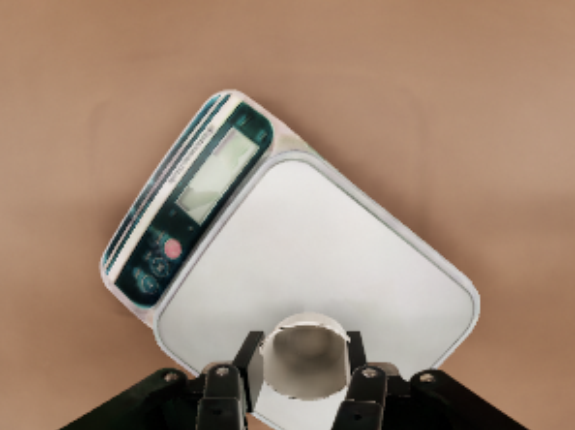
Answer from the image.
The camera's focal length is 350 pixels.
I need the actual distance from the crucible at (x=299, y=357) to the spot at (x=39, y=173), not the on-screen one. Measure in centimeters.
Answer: 23.4 centimeters
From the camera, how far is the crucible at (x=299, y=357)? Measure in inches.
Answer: 6.7 inches
